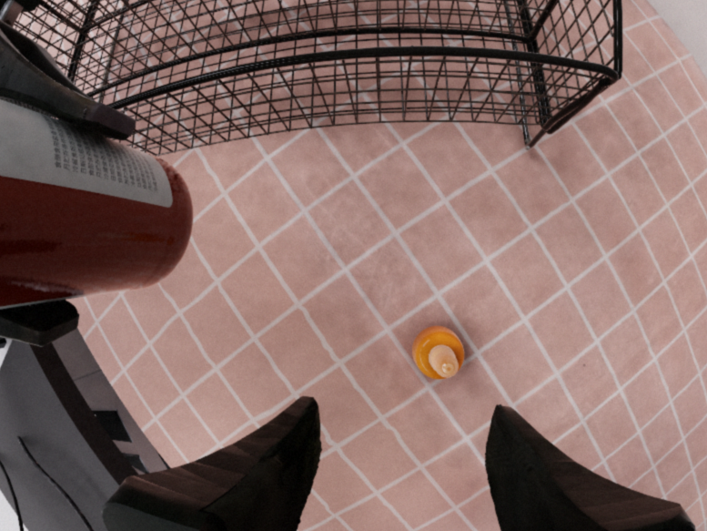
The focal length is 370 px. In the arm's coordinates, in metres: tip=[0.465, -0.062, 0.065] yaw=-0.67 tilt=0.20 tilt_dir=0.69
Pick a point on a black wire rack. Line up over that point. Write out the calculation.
Black wire rack: at (530, 36)
Spot straight below the gripper: (399, 349)
Gap right in the picture ≈ 0.070 m
Gap up in the picture ≈ 0.201 m
Picture right, in the arm's axes = (cos(yaw), sin(yaw)) = (cos(-0.67), sin(-0.67)) = (0.784, -0.621)
Picture up, in the arm's axes = (-sin(yaw), cos(yaw)) = (0.621, 0.784)
Move = gap right × picture right + gap up × picture up = 0.070 × (0.784, -0.621) + 0.201 × (0.621, 0.784) = (0.180, 0.114) m
Goal = tip + move = (0.465, -0.062) + (0.180, 0.114) = (0.645, 0.052) m
Length of the move = √(0.180² + 0.114²) = 0.213 m
Lined up before moving (within 0.02 m)? 0.213 ≥ 0.02, so no
